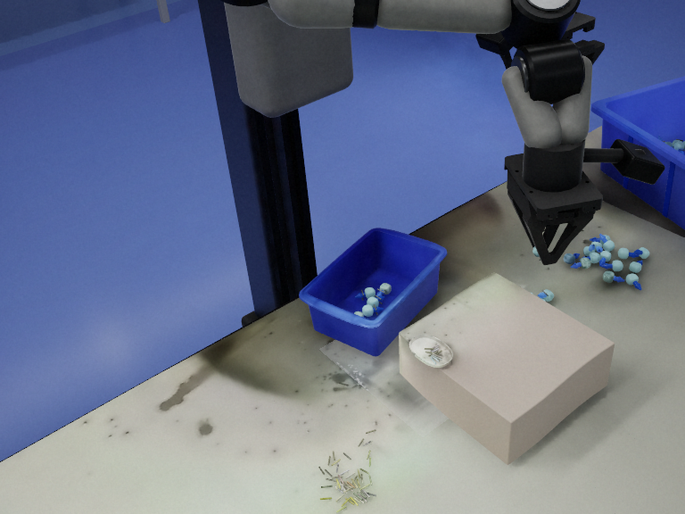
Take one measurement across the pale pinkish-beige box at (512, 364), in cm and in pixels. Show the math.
Actual span ≈ 15.9 cm
Opposite edges: (441, 305), (570, 413)
Apparent span = sqrt((570 - 441)^2 + (413 - 305)^2) = 168 px
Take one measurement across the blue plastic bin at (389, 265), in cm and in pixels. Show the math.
Actual span ≈ 15.4 cm
Opposite edges: (327, 336), (418, 237)
Apparent span = sqrt((418 - 327)^2 + (336 - 237)^2) = 134 px
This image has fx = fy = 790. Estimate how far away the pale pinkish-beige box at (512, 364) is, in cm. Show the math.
Depth = focal length * actual span / apparent span = 790 * 15.9 / 168 = 74.8 cm
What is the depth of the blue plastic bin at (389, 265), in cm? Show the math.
Depth = focal length * actual span / apparent span = 790 * 15.4 / 134 = 90.8 cm
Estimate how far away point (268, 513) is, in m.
0.682
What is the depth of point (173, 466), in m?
0.731
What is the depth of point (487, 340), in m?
0.750
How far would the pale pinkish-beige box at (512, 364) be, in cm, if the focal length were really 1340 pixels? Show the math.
Depth = focal length * actual span / apparent span = 1340 * 15.9 / 168 = 126.8 cm
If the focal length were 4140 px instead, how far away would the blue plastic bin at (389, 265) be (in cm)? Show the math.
Depth = focal length * actual span / apparent span = 4140 * 15.4 / 134 = 475.8 cm
